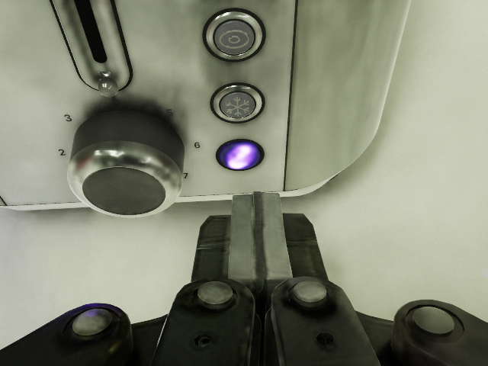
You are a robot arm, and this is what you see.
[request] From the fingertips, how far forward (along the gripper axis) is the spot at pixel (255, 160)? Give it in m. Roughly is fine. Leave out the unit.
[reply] 0.01
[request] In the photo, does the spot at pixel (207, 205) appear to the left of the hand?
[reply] yes
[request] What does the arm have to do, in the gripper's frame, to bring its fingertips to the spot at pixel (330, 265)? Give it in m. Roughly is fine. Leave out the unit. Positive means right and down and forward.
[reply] 0.02, 0.03, 0.02
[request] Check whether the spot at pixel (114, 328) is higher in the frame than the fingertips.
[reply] no
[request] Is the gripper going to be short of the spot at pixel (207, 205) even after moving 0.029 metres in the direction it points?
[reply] yes
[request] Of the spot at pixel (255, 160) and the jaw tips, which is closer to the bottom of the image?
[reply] the jaw tips
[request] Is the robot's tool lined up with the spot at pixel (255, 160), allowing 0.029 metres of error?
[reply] yes
